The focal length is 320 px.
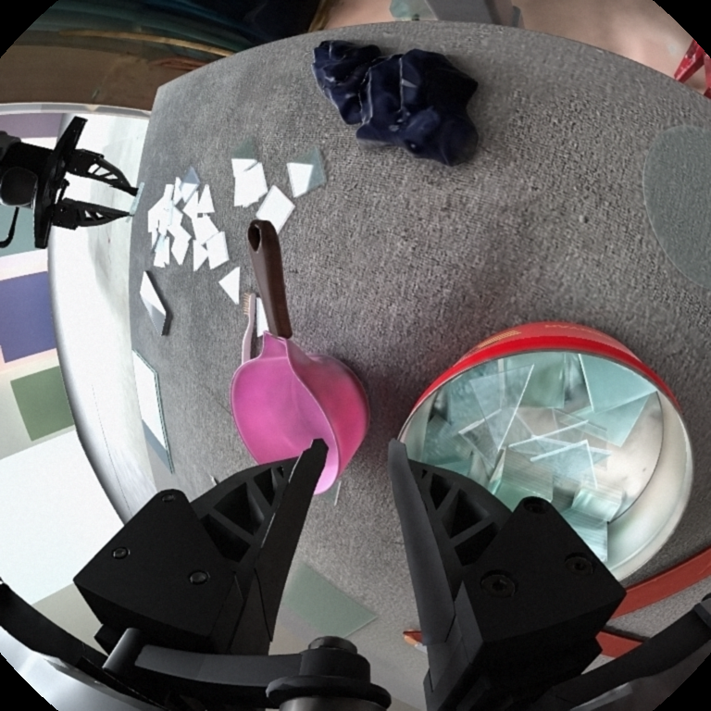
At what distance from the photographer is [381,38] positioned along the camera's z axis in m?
0.24

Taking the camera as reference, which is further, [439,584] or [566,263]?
[566,263]

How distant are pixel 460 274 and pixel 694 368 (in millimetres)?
251

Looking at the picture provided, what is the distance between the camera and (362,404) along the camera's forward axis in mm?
348

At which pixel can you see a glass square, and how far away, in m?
(310,162), 0.329 m

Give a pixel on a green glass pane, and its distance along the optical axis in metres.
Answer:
(322, 616), 0.608 metres

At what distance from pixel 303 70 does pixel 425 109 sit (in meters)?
0.21

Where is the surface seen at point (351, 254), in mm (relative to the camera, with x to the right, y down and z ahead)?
(-5, -111, 338)

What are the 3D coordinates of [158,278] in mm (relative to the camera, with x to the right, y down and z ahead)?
(-437, -172, 603)

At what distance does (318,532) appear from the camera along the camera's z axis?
0.50 metres

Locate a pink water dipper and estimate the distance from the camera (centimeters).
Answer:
(309,398), 42.2 centimeters

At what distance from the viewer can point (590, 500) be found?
23.0cm

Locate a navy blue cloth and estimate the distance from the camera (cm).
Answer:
[396,85], 24.2 cm

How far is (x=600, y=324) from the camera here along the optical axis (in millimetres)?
220

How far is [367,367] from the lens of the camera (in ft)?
1.19

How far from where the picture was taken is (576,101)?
0.561 feet

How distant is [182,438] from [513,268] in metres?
0.80

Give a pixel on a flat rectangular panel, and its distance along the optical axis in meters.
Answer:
(143,374), 0.764 meters

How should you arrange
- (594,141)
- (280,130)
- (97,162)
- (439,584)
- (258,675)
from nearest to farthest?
(258,675), (439,584), (594,141), (97,162), (280,130)

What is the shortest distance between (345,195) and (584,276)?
25.5cm

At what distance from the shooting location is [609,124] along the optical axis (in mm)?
162

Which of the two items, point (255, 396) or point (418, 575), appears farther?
point (255, 396)
